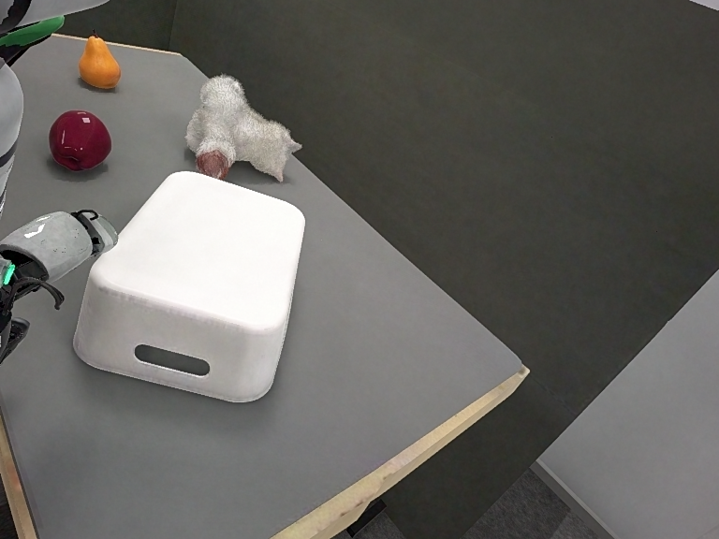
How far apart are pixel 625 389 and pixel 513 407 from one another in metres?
0.61

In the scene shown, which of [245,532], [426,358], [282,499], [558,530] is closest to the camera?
[245,532]

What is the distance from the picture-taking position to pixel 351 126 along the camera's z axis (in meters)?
1.12

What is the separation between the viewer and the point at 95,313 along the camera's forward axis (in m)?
0.43

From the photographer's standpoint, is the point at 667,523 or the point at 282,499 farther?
the point at 667,523

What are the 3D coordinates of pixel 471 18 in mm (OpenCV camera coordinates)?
(206, -463, 878)

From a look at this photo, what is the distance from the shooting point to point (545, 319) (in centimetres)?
89.5

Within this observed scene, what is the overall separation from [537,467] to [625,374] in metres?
0.46

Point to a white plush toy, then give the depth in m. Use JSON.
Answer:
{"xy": [231, 117], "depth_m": 0.800}

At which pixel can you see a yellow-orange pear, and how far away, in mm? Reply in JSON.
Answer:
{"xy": [104, 76], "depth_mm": 922}

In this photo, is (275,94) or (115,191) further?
(275,94)

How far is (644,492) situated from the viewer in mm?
1393

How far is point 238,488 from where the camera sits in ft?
1.36

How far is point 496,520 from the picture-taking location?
141.5 cm

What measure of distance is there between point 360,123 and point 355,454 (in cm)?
80.9

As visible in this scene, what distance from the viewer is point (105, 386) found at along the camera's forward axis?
1.462 feet

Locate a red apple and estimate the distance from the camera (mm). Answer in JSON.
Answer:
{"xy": [80, 152], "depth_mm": 666}

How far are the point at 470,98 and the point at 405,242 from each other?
1.093 ft

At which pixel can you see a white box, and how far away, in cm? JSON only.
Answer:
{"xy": [198, 230], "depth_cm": 52.6}

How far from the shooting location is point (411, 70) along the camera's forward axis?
984 mm

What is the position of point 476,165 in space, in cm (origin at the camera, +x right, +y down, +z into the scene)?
(22.8, -20.3, 92.7)
